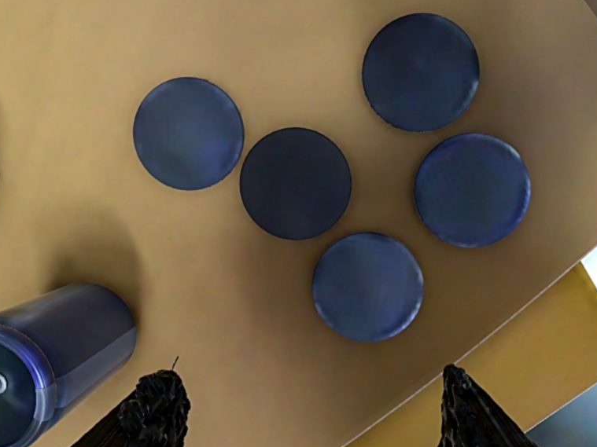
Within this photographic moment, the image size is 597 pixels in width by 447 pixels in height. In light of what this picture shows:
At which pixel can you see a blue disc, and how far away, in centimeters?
[359,305], 16.2 centimeters

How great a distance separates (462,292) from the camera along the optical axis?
15.9 centimetres

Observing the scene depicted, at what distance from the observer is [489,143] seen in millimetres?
150

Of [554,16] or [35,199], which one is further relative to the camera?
[35,199]

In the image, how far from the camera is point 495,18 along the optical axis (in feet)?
0.48

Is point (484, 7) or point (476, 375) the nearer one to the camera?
point (484, 7)

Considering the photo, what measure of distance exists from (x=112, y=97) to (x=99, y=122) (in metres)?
0.01

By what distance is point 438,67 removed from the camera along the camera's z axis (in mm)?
150

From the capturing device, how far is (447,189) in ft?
0.50

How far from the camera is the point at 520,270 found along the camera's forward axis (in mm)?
156

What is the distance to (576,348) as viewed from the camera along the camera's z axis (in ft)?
0.55

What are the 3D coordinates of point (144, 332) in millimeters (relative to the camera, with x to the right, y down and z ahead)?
(-58, 41, 175)

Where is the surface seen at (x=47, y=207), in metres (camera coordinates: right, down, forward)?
(-0.093, -0.006, 0.175)

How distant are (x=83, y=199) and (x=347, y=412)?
4.97 inches

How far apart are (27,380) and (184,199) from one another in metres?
0.07

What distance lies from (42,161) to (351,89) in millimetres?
117

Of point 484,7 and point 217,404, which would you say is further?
point 217,404

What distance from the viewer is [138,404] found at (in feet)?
0.24
